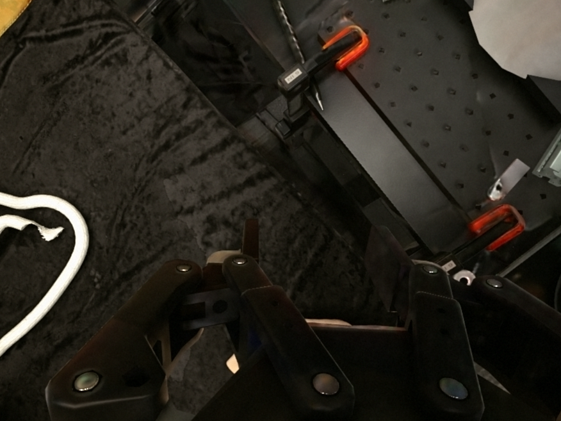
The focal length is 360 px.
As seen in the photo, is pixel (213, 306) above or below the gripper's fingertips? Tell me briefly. In the photo, pixel (213, 306) is below the gripper's fingertips.
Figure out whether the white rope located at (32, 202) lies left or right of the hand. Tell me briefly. Left!
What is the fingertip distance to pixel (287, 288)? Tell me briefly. Around 23.1 cm to pixel (287, 288).
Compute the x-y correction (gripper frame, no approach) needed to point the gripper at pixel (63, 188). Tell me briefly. You'd move 26.4 cm left and 6.4 cm down.
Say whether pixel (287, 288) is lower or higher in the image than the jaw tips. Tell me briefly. Pixel (287, 288) is lower in the image.
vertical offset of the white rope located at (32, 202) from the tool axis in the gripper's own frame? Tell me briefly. The gripper should go 7.2 cm down.
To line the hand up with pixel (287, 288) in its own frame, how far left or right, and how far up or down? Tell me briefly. You'd move 0.7 cm right and 14.9 cm down.
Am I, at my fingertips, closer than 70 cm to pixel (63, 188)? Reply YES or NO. YES
